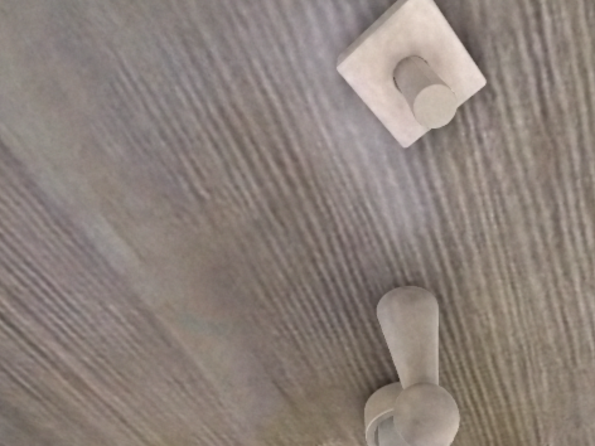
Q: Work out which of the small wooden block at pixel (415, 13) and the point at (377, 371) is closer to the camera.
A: small wooden block at pixel (415, 13)
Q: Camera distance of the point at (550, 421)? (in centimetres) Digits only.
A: 20.0
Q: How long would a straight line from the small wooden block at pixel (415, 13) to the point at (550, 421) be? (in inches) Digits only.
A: 7.7
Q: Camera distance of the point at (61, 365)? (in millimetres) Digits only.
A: 209
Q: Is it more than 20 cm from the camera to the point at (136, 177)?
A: no
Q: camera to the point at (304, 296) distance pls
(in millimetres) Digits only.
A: 177
